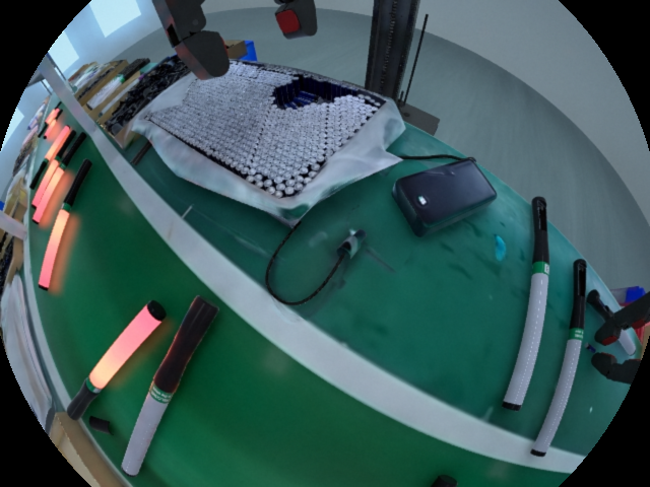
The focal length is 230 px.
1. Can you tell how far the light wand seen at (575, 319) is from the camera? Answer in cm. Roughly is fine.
approximately 20 cm
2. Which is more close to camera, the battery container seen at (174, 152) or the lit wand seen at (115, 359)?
the lit wand
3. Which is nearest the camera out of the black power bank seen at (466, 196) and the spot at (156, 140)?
the black power bank seen at (466, 196)
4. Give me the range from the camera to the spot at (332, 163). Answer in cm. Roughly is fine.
approximately 25 cm
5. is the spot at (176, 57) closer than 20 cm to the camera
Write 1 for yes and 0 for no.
0
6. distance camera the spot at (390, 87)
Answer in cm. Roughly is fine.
approximately 75 cm
